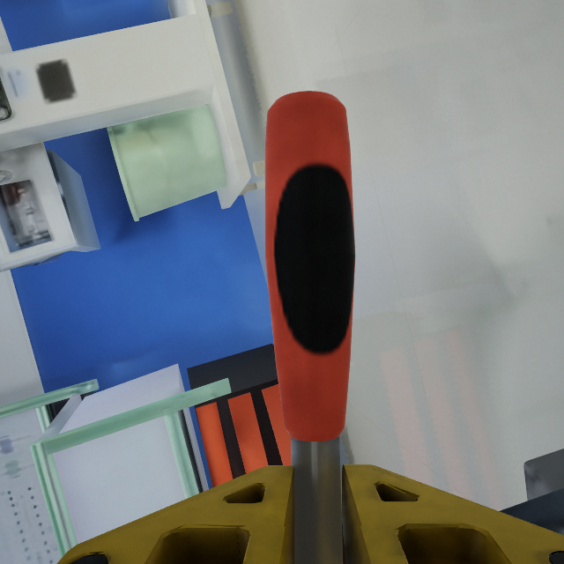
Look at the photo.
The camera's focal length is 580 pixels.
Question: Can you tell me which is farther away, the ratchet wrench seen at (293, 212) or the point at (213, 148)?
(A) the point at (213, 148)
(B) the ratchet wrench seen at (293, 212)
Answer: A

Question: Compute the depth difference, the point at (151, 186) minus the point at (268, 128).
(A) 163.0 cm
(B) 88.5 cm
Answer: A

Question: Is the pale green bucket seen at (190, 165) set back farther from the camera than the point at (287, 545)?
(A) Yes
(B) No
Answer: A

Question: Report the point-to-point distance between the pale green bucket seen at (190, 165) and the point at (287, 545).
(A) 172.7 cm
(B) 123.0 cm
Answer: A

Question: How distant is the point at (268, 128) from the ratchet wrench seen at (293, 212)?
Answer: 1.6 cm.

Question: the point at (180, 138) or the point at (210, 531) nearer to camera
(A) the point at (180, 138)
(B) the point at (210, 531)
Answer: B

